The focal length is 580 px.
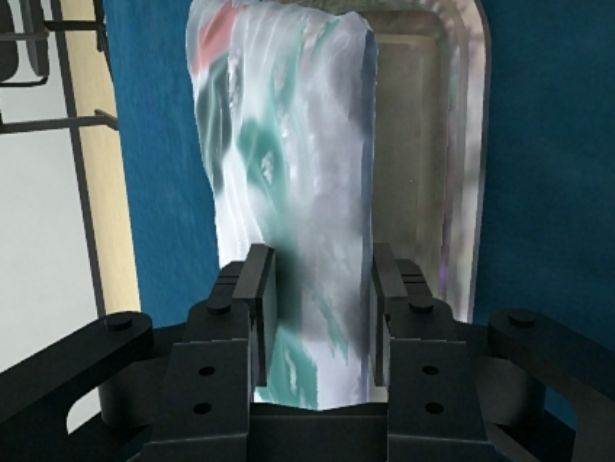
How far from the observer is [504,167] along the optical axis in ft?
0.44

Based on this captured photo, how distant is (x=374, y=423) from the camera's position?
0.08 metres

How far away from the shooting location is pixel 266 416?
86 mm

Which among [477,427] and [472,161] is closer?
[477,427]

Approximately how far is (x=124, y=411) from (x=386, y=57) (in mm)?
108

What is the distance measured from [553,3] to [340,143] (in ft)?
0.17

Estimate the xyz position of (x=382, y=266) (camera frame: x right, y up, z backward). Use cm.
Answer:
(1.8, -0.8, -13.8)

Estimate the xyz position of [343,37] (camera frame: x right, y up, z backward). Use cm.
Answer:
(0.7, 3.9, -11.5)

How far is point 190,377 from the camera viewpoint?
0.09 metres

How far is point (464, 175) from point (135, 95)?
0.33 m

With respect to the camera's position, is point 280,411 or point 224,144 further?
point 224,144

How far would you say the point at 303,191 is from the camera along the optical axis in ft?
0.43

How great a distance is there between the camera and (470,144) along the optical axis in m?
0.14

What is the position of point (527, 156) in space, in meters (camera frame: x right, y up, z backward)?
(0.049, 0.017, -0.128)

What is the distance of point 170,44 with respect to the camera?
0.33 metres

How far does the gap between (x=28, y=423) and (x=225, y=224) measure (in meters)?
0.11

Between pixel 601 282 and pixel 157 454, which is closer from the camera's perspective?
pixel 157 454

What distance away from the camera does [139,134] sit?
425 millimetres

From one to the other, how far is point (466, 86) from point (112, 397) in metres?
0.10

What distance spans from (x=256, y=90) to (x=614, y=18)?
80 millimetres

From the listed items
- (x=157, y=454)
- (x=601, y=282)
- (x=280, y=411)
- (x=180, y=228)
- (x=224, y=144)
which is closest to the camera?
(x=157, y=454)

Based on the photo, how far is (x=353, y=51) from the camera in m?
0.12

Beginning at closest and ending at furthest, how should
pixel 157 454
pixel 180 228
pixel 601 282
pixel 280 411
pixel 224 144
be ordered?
pixel 157 454, pixel 280 411, pixel 601 282, pixel 224 144, pixel 180 228
